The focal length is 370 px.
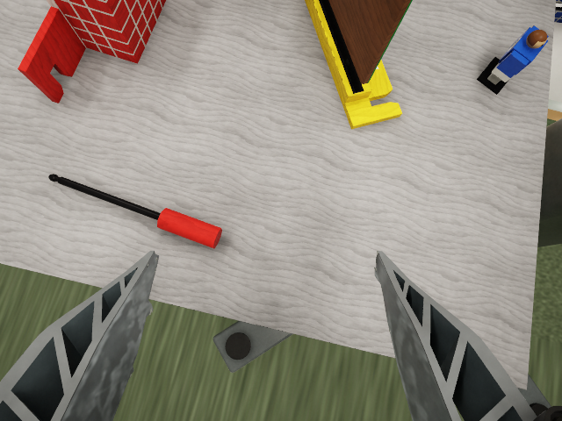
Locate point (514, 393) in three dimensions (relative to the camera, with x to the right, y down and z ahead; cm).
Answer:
(5.1, 4.0, 8.1)

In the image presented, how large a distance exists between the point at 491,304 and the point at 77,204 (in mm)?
294

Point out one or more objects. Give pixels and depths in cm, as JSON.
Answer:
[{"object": "red goal", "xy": [61, 36], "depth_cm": 24.8}, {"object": "blue keeper", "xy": [520, 51], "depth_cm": 25.5}, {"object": "red-handled rod", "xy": [190, 226], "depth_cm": 23.8}]

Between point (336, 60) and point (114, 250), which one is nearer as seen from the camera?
point (114, 250)

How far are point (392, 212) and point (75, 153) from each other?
22.8cm

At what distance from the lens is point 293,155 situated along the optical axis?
0.884ft

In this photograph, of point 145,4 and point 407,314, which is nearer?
point 407,314

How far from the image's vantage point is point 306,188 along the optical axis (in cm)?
26.5

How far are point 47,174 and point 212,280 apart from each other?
135 millimetres

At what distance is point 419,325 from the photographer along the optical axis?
96 millimetres

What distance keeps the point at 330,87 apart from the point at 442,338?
224 mm

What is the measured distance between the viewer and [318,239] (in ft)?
0.84

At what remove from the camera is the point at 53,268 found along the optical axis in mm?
241

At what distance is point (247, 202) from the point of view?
10.22 inches

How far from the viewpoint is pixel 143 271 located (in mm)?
117

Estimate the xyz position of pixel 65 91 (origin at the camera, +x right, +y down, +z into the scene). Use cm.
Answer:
(-15.7, -8.7, 26.8)

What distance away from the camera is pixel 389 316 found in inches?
4.51

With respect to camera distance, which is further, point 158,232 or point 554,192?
point 554,192
